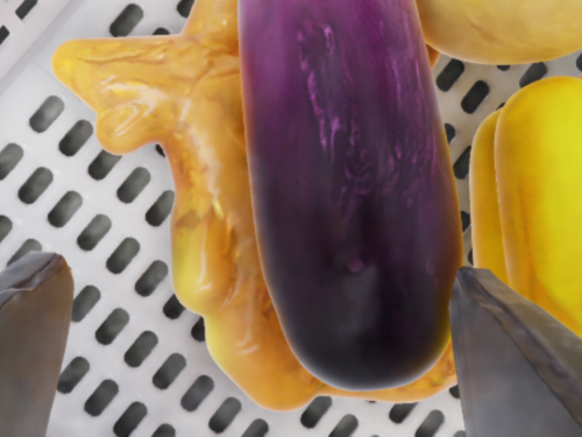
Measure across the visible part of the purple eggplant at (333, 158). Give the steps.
Actual size ≈ 4.3 cm
Endpoints: (247, 169), (448, 144)
Size in the image = √((448 - 247)² + (169 - 144)²) = 203 px
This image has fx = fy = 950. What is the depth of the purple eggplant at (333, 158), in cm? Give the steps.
Depth = focal length · actual size / size in the image = 950 · 4.3 / 203 = 20.1 cm
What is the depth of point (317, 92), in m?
0.193
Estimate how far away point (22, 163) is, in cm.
24.2
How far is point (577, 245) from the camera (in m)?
0.205
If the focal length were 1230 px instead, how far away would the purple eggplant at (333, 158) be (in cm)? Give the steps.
Depth = focal length · actual size / size in the image = 1230 · 4.3 / 203 = 26.1 cm
